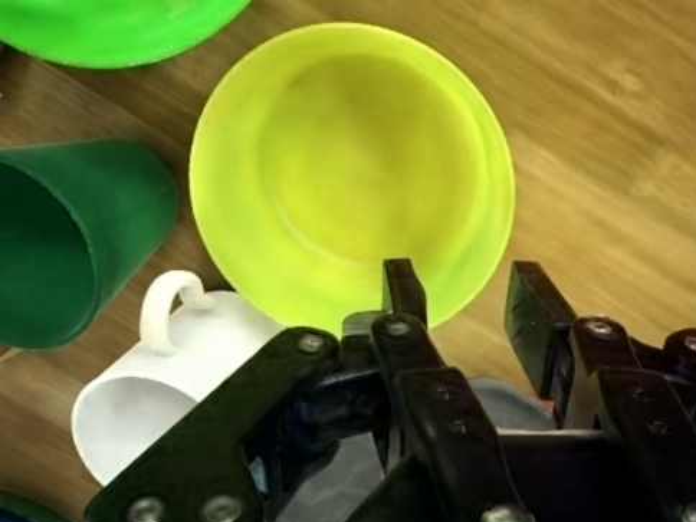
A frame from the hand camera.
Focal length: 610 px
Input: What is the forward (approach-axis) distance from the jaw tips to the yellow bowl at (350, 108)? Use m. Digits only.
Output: 0.11
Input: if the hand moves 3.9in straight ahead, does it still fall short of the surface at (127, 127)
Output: yes
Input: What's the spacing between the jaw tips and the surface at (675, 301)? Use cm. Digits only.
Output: 14
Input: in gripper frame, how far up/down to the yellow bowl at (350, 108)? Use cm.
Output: 3 up
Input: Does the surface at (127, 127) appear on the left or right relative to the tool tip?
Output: left
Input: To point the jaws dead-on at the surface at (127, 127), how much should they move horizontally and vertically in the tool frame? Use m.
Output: 0.13 left, 0.02 up
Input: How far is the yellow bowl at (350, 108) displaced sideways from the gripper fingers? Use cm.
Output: 3 left
